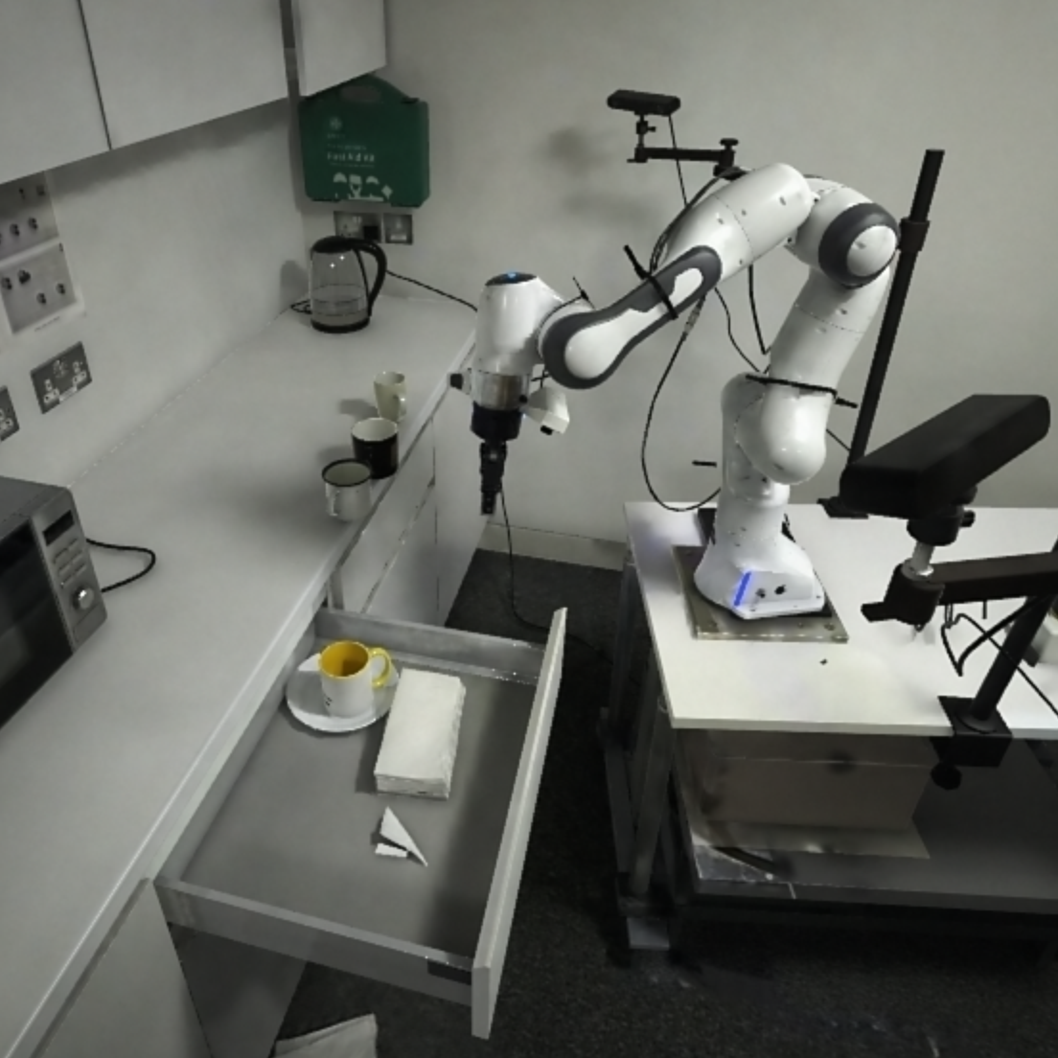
Q: Looking at this photo, what's the depth of the clear glass kettle at pixel (328, 255) (feet)? Answer in JSON.
A: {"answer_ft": 7.1}
Q: check: width of the clear glass kettle at pixel (328, 255) < 0.3 ft? Answer in JSON.
A: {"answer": false}
Q: need distance the white cupboard door at pixel (184, 2) to the white mug at pixel (351, 658)
Report lengths in feet. Answer in JSON.
A: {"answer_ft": 3.5}
